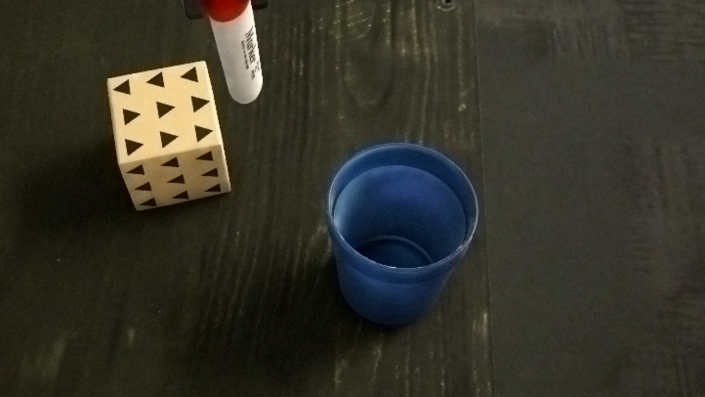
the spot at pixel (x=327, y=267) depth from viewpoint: 23.7 inches.
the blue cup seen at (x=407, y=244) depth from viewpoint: 24.0 inches.
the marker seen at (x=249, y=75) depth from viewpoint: 19.1 inches.
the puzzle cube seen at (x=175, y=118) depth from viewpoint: 22.8 inches.
